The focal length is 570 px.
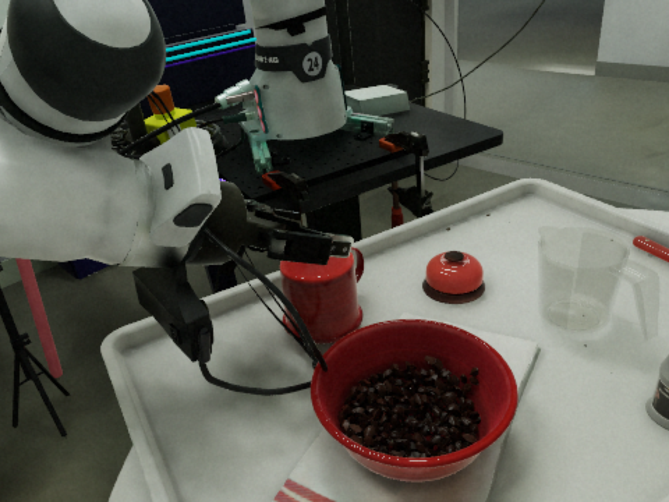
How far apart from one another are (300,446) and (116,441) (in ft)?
3.843

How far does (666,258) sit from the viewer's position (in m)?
0.677

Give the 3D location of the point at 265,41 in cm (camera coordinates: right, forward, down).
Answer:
(-10.3, 84.4, -31.3)

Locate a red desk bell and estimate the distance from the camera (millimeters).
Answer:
(462,285), 637 millimeters

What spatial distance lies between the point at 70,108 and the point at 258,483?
12.58 inches

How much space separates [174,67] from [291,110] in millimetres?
480

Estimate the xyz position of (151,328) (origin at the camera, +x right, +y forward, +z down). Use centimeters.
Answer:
(-20.5, 62.7, 8.7)

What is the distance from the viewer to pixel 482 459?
0.459m

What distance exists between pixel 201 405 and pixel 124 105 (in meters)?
0.298

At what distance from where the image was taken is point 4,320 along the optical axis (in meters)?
1.376

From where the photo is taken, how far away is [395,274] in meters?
0.712

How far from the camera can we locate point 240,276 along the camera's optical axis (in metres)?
2.123

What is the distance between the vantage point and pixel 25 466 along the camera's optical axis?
142.4 cm

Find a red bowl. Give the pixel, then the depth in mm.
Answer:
[499,396], 462 mm

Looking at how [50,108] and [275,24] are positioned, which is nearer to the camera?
[50,108]

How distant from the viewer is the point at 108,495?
1.329 metres

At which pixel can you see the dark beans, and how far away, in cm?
(399, 426), 48.8 cm

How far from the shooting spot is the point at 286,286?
59.5 cm

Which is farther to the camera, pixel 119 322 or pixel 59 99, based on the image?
pixel 119 322

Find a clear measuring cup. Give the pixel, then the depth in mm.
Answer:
[565, 254], 614 mm
